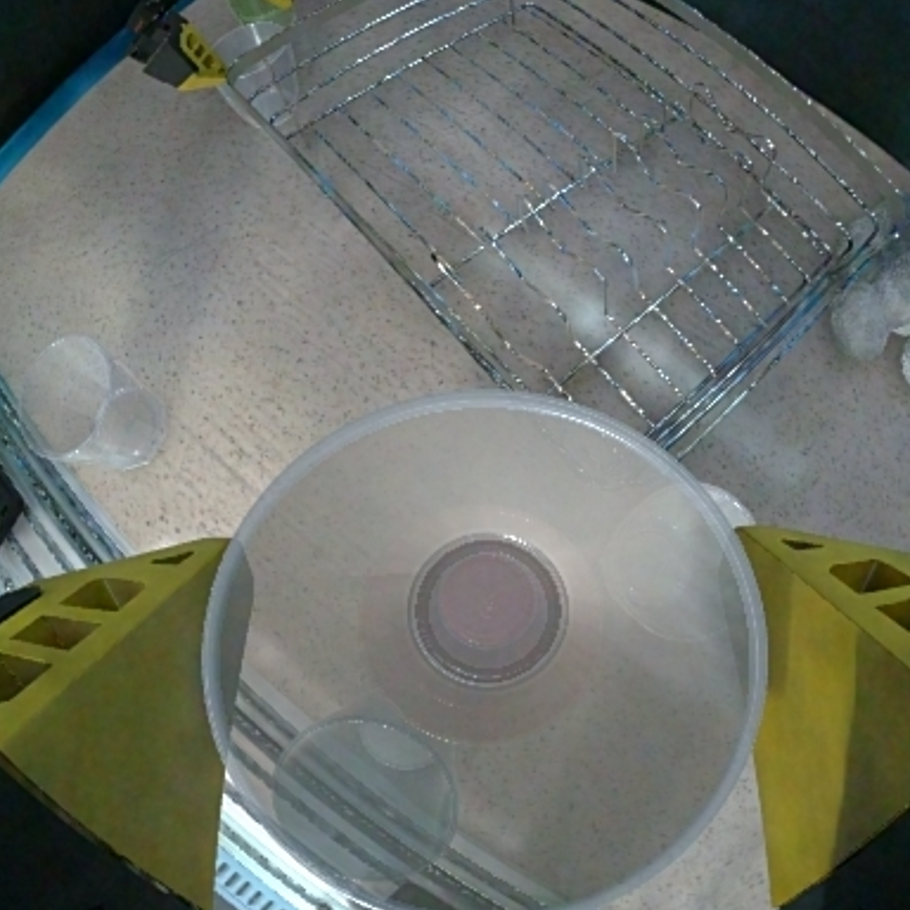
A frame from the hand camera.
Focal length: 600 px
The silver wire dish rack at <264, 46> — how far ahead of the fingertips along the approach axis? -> The silver wire dish rack at <264, 46> is 37.7 cm ahead.
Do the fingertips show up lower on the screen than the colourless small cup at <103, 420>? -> Yes.
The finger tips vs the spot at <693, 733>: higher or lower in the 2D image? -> The finger tips are higher in the 2D image.
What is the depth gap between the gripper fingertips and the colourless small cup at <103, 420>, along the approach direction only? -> Roughly 19.5 cm.
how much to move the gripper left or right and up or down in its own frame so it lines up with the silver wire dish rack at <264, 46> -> The sideways and vertical offset from the gripper's axis to the silver wire dish rack at <264, 46> is 15.8 cm left and 12.0 cm up.
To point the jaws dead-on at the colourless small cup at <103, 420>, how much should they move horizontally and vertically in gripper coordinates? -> The alignment correction needed for the colourless small cup at <103, 420> in gripper coordinates is 22.7 cm left and 9.1 cm down.
